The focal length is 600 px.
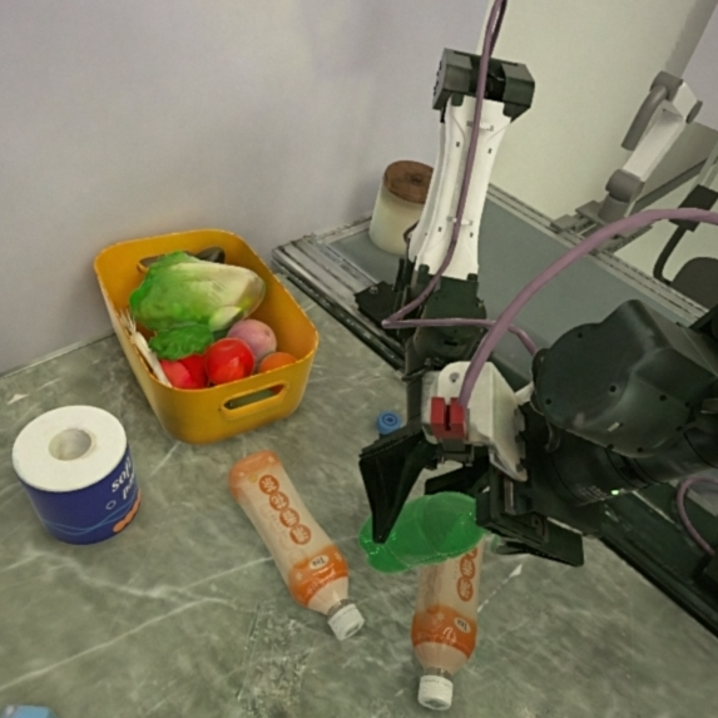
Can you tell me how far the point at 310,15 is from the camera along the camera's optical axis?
33.12 inches

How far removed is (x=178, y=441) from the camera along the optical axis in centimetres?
75.0

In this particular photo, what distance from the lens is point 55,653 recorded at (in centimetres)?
56.2

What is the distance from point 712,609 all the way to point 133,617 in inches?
24.99

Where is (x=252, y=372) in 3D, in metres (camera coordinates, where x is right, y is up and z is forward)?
(-0.137, -0.018, 0.774)

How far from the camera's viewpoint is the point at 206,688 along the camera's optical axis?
55.7cm

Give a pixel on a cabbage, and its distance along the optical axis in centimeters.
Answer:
(164, 282), 78.5 centimeters

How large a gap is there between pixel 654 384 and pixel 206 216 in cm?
78.3

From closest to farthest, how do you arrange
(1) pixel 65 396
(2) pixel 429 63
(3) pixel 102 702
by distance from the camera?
(3) pixel 102 702
(1) pixel 65 396
(2) pixel 429 63

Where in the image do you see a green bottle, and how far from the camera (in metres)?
(415, 531), 0.518 metres

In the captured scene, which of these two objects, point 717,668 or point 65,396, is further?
point 65,396

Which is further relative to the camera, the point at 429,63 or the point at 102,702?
the point at 429,63

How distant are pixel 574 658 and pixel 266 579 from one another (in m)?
0.336

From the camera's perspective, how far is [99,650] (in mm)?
568

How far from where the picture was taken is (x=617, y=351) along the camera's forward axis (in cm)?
28.5

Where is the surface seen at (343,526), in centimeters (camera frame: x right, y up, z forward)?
(-1.7, -19.6, 69.5)

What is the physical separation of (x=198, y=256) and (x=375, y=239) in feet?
1.169

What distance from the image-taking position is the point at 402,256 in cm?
110.0

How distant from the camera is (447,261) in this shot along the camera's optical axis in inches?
24.14

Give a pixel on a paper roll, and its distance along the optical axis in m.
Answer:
(78, 480), 0.567 m
